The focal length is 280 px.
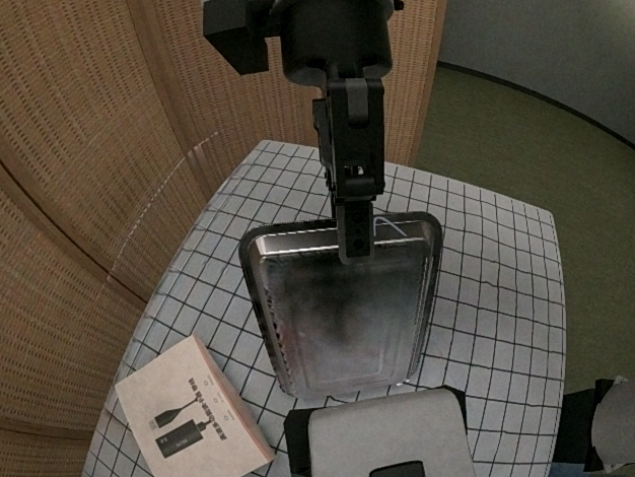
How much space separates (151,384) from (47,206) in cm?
45.6

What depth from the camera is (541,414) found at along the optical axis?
0.27 m

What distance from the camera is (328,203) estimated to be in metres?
0.52

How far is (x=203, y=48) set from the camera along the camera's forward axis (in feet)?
2.23

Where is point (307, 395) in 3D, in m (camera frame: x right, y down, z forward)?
(-0.013, 0.192, 0.306)

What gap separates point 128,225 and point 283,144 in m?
0.51

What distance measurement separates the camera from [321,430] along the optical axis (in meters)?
0.09

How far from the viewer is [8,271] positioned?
313 millimetres

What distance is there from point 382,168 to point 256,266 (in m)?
0.13

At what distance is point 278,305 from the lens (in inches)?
9.24

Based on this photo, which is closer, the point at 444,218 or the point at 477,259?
the point at 477,259

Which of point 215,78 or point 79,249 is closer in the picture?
point 79,249

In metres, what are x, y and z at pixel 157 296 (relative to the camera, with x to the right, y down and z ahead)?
(-0.273, 0.098, 0.418)

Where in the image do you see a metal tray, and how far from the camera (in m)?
(384, 318), 0.253 m

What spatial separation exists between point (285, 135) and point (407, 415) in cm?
114.1

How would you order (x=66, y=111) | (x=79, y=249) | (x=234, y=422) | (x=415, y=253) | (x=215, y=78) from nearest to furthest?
(x=415, y=253), (x=234, y=422), (x=66, y=111), (x=79, y=249), (x=215, y=78)

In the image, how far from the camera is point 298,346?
0.26 metres

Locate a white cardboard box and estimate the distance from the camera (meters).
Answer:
(185, 438), 0.260 meters

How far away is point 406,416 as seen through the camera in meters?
0.09
